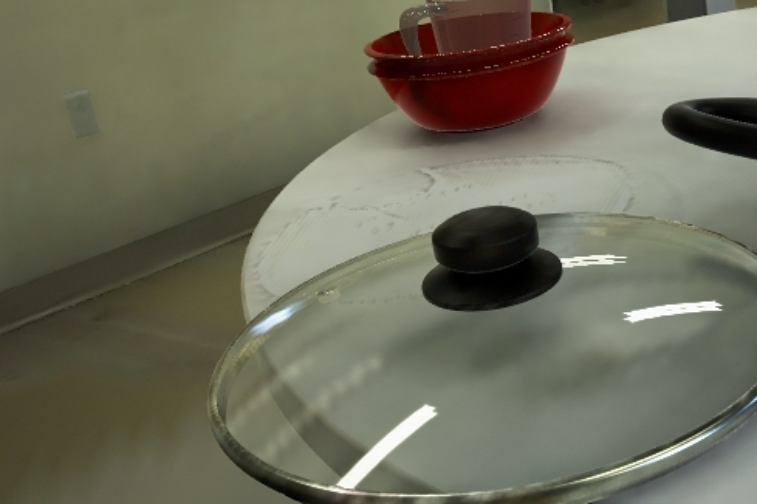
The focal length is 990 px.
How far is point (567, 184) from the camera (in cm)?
61.6
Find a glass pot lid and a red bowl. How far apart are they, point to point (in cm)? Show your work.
Glass pot lid: pixel (567, 407), depth ≈ 33.8 cm
Red bowl: pixel (448, 102), depth ≈ 72.6 cm
Gap across the image ≈ 15.2 cm
Depth gap = 72.6 - 33.8 = 38.8 cm
Straight-line distance = sqrt(gap across the image^2 + depth gap^2) = sqrt(15.2^2 + 38.8^2) = 41.7 cm
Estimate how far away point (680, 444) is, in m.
0.32
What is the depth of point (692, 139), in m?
0.32
